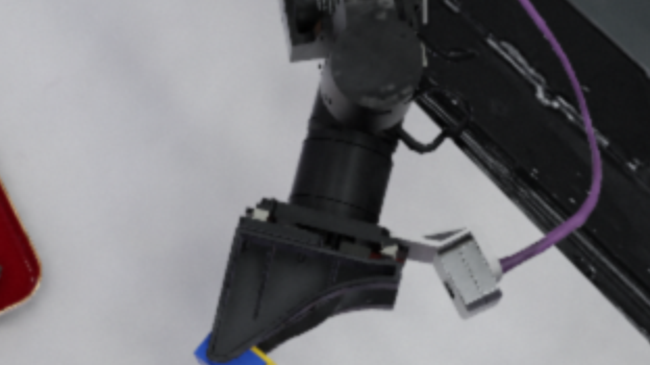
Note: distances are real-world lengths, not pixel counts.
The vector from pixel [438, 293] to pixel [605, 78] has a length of 0.2 meters.
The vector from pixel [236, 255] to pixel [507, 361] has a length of 0.4 meters.
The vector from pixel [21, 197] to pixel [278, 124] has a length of 0.2 meters.
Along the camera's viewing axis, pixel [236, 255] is 1.0 meters out.
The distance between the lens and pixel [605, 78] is 1.5 meters.
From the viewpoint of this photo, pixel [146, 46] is 1.5 meters away.
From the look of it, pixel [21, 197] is 1.4 meters from the camera.
